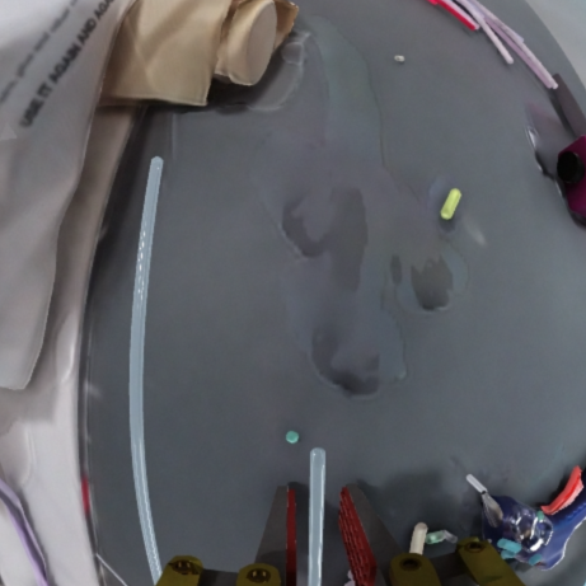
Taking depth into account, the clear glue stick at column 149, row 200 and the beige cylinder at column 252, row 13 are 110 mm apart.
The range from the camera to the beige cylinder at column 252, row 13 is 106 mm.
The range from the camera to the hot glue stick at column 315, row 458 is 124 mm.
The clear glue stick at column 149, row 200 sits 142 mm from the camera.
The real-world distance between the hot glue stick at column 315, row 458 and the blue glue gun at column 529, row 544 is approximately 141 mm.
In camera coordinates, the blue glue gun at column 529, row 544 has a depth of 93 mm.
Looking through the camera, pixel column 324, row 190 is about 149 mm away.
